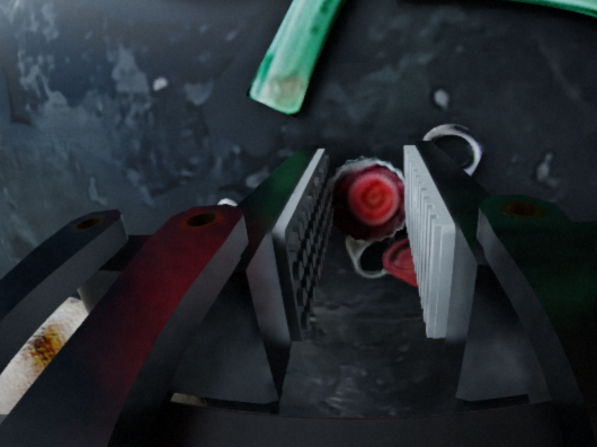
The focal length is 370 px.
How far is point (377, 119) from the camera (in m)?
0.111
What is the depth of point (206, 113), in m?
0.112
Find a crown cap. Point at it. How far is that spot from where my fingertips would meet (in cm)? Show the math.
Where the fingertips would meet: at (367, 185), depth ≈ 10.4 cm
Crown cap: at (370, 189), depth ≈ 10.8 cm
Forward = object depth − fingertip depth = 10.8 − 10.4 = 0.4 cm
Right of the fingertips ≈ 0.1 cm
Down from the fingertips ≈ 0.1 cm
Distance = √(forward² + right² + down²) = √(0.4² + 0.1² + 0.1²) = 0.4 cm
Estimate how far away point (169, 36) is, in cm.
10.1
